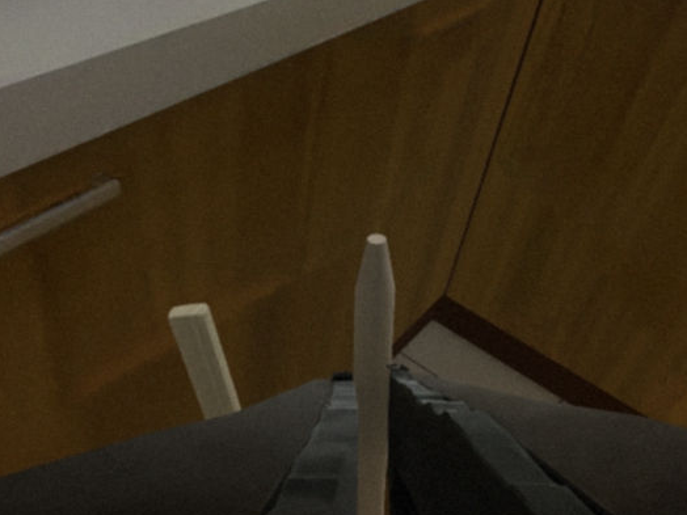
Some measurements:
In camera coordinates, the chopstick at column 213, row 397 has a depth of 5.6 in.
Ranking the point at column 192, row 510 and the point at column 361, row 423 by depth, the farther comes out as the point at column 361, row 423.
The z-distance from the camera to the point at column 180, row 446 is 1.6 in.
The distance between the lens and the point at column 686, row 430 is 1.6 in.
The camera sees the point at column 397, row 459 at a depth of 2.9 in.
